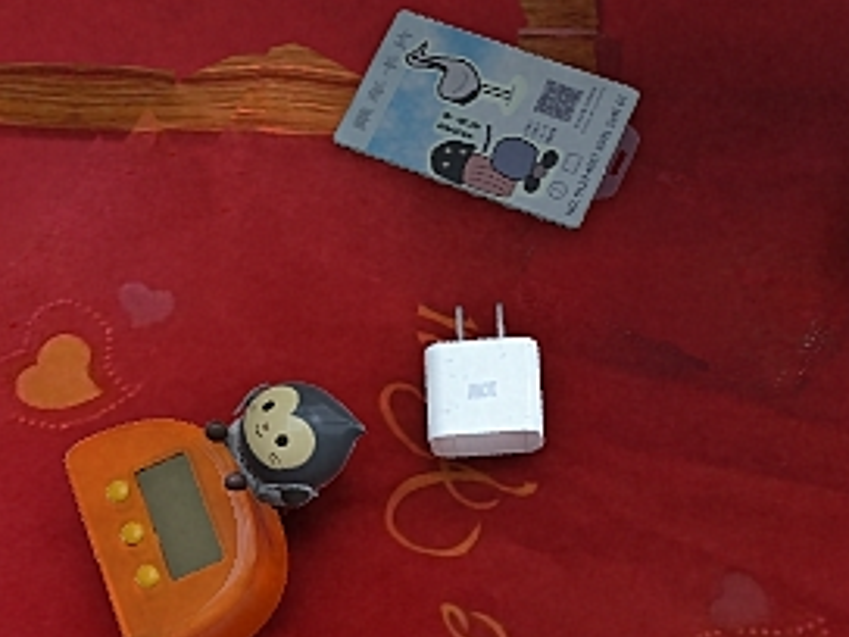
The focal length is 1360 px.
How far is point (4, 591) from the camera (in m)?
0.420
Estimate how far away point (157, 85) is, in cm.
46.8
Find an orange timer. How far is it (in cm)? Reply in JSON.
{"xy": [182, 588], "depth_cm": 37.6}
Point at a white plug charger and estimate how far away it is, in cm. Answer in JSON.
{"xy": [476, 416], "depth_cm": 40.5}
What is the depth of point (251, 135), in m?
0.460
